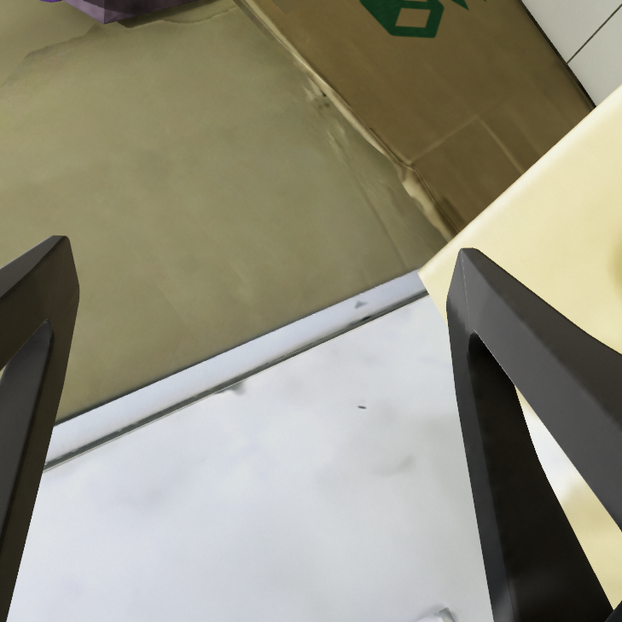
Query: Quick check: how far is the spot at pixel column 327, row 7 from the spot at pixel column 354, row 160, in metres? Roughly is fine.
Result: Around 0.23m.
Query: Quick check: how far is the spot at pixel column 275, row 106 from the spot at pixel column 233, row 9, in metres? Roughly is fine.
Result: Around 0.19m.
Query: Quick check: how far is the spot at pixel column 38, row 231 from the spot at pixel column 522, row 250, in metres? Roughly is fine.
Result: Around 0.74m.
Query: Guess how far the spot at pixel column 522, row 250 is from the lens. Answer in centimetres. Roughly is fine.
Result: Approximately 25cm.
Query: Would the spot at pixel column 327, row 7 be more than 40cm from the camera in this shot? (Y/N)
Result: Y.
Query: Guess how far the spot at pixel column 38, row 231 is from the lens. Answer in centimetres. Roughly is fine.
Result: Its depth is about 85cm.
